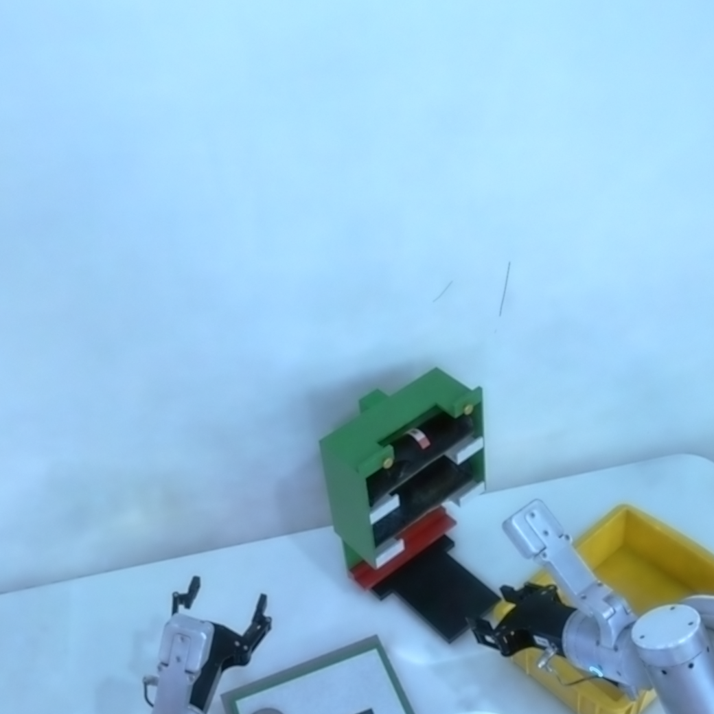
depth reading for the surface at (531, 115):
105.9 cm
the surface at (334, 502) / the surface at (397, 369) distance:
18.6 cm
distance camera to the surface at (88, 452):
123.4 cm
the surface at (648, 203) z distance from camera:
115.6 cm
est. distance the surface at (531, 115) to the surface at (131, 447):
62.3 cm
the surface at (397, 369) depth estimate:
124.1 cm
